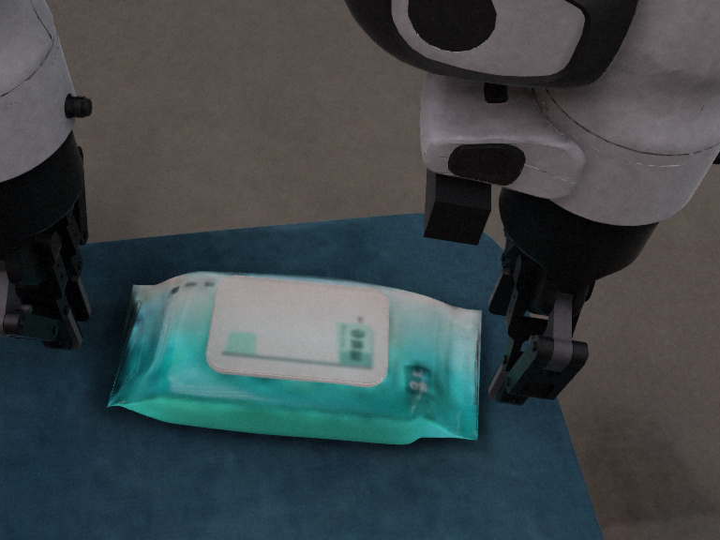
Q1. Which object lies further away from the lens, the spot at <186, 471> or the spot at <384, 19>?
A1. The spot at <186, 471>.

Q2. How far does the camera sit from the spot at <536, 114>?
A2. 44.5 cm.

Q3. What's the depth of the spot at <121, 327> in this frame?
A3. 65.9 cm.

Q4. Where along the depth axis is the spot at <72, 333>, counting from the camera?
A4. 60.0 cm.

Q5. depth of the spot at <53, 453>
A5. 60.2 cm.

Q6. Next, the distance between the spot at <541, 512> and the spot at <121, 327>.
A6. 28.2 cm.

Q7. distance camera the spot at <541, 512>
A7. 59.9 cm.

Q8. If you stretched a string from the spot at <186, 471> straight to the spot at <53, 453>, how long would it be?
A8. 7.9 cm.

